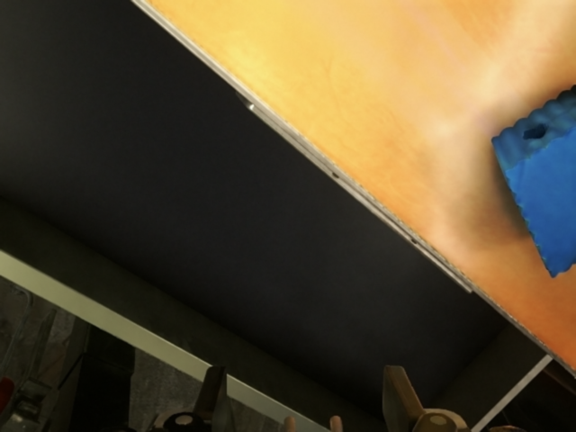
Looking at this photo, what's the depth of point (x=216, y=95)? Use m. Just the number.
0.406

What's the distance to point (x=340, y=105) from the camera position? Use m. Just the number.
0.212

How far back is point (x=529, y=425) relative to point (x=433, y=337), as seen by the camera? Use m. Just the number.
0.753

